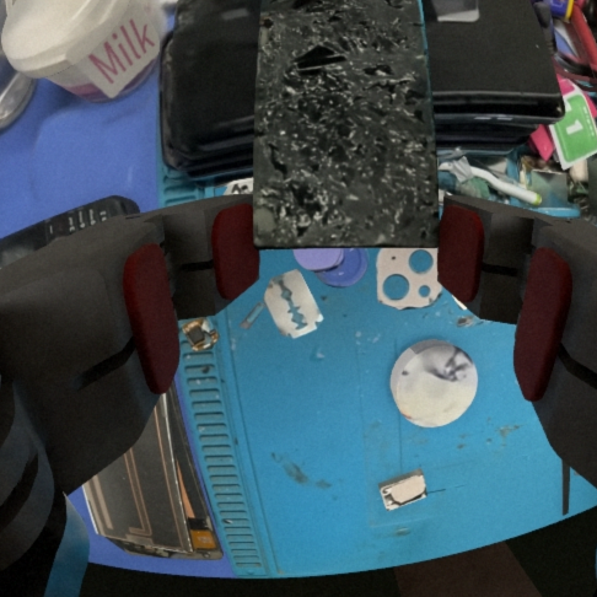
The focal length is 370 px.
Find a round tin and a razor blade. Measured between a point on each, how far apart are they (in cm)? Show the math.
Round tin: pixel (448, 375), depth ≈ 18.4 cm
Razor blade: pixel (306, 318), depth ≈ 18.8 cm
Difference across the image ≈ 8.0 cm
Depth difference = 18.8 - 18.4 = 0.4 cm
Total distance = sqrt(difference across the image^2 + depth difference^2) = sqrt(8.0^2 + 0.4^2) = 8.0 cm
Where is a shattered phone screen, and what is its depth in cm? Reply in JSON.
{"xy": [332, 108], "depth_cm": 12.3}
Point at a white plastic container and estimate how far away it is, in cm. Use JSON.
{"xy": [70, 37], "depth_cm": 9.3}
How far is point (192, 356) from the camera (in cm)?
18.8
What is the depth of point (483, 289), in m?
0.11
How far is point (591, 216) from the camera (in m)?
0.19
